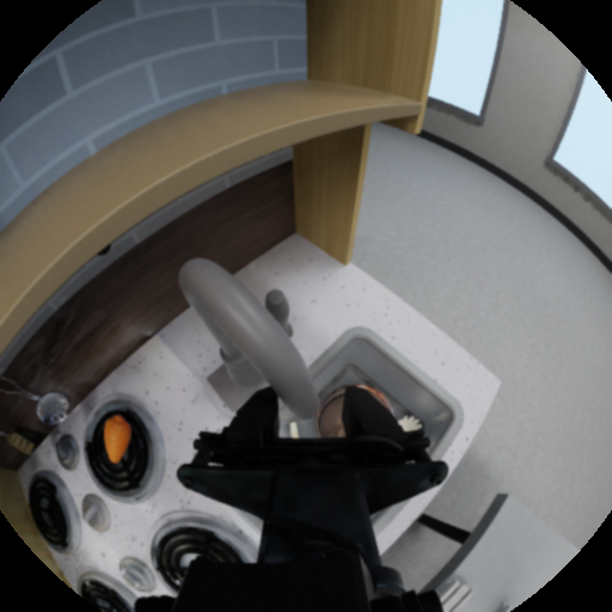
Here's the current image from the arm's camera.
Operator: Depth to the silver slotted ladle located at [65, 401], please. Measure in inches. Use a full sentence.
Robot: Seen from the camera, the silver slotted ladle located at [65, 401] lies at a depth of 8.1 inches.
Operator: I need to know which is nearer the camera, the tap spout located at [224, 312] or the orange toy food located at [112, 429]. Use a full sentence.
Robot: Of the tap spout located at [224, 312] and the orange toy food located at [112, 429], the one in front from the camera's view is the tap spout.
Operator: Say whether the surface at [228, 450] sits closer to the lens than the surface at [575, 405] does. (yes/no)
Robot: Yes
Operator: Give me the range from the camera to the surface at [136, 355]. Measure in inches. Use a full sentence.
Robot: From the lens, the surface at [136, 355] is about 11.3 inches away.
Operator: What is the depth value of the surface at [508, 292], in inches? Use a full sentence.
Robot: In camera coordinates, the surface at [508, 292] has a depth of 42.4 inches.
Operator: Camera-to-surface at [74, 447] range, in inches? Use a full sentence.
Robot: The surface at [74, 447] sits 7.9 inches from the camera.
